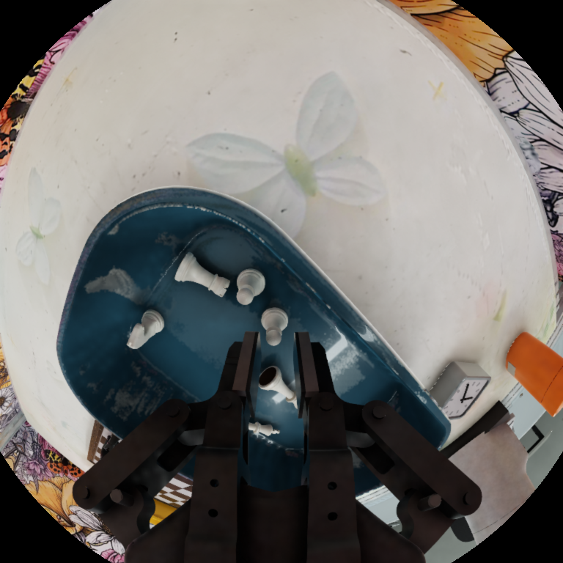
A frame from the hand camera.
The distance from the fingertips to the white chess pawn at [271, 324] is 21 mm.
The arm's lateral step to align the jaws with the point at [341, 96] is 37 mm right.
You point straight at the point at [338, 391] after moving 46 mm right and 66 mm down.
To line up with the point at [133, 75], the gripper must shift left.
